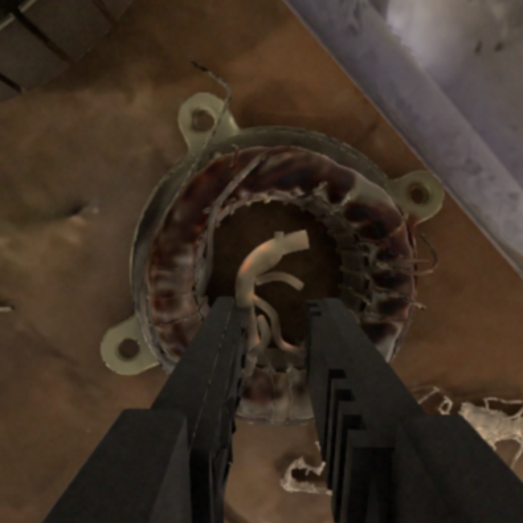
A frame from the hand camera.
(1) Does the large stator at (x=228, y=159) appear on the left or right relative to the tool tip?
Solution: left
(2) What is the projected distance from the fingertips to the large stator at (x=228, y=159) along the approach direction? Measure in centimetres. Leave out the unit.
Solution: 2.2
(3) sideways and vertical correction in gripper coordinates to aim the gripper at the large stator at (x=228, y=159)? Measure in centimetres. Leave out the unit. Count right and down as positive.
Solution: [-1.3, -3.9]
